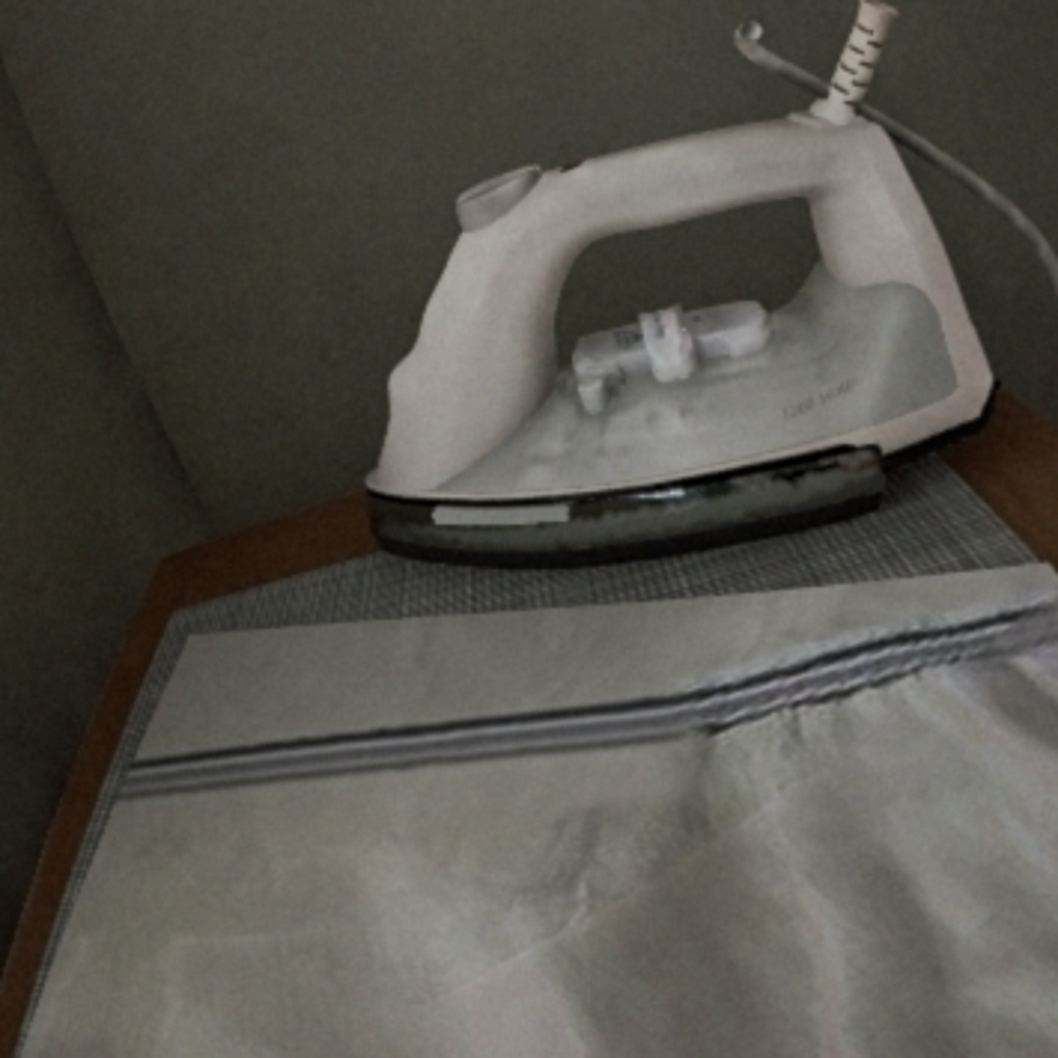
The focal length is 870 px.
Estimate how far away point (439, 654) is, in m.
0.293
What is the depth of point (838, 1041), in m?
0.149
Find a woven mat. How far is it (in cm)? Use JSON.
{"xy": [919, 523], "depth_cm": 28.1}
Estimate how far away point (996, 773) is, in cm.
18.9
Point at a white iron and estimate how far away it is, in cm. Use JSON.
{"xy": [663, 412], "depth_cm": 29.6}
